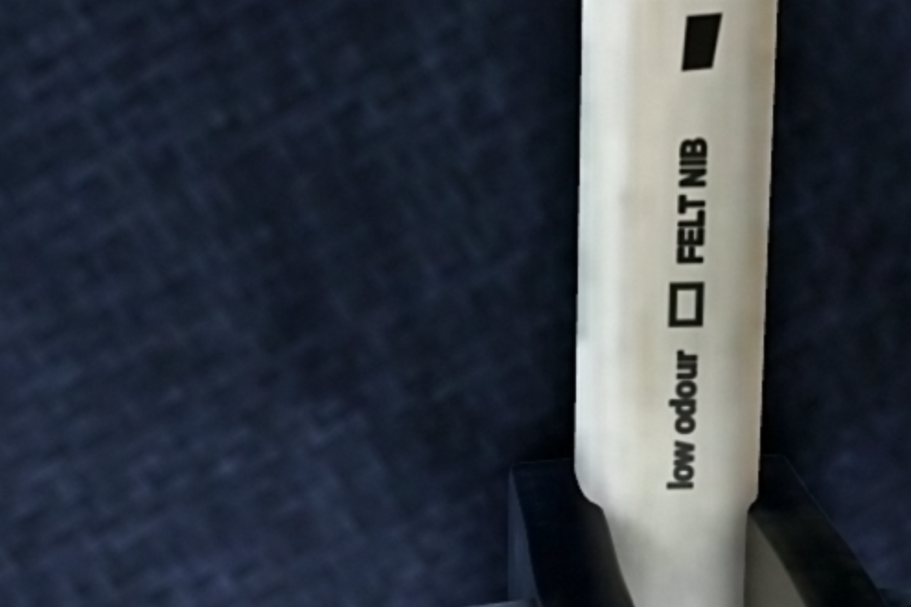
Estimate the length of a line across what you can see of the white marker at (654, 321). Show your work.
Physical size: about 1.7 cm
Opposite edges: (578, 319), (763, 326)
Size in the image = sqrt((763 - 578)^2 + (326 - 319)^2) = 185 px
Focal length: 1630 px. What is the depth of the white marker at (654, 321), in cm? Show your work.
Depth = focal length * physical size / size in the image = 1630 * 1.7 / 185 = 15.0 cm
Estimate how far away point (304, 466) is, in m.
0.169
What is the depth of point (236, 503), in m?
0.170
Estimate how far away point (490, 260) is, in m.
0.164
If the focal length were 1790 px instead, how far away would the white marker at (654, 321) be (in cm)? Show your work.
Depth = focal length * physical size / size in the image = 1790 * 1.7 / 185 = 16.4 cm
